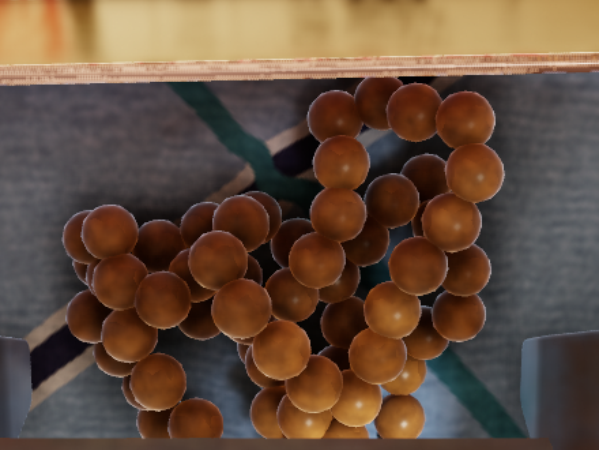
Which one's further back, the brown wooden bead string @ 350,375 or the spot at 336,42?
I think the brown wooden bead string @ 350,375.
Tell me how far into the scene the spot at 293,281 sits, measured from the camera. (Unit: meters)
I'd estimate 0.180 meters.
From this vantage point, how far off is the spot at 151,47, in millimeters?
148 millimeters, roughly.
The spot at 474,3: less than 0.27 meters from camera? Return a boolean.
true
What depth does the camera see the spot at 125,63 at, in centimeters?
Approximately 13.7 centimeters.
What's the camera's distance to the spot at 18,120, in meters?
About 0.189 meters.
